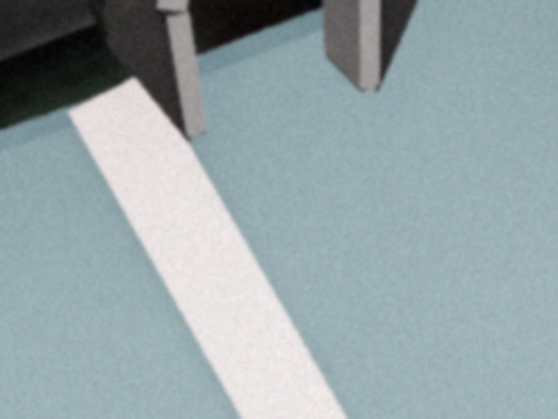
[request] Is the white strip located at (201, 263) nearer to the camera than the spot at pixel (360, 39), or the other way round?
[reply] The spot at pixel (360, 39).
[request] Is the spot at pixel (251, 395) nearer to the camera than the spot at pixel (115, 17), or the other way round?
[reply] The spot at pixel (115, 17).
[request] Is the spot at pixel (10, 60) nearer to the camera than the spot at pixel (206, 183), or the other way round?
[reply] The spot at pixel (206, 183).
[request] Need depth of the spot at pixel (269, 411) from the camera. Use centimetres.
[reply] Around 31.3 cm.
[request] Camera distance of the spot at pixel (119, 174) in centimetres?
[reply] Around 31.9 cm.
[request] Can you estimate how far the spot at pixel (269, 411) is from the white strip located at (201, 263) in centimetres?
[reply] Around 6.2 cm.
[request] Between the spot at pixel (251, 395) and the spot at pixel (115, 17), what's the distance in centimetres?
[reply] Around 16.0 cm.
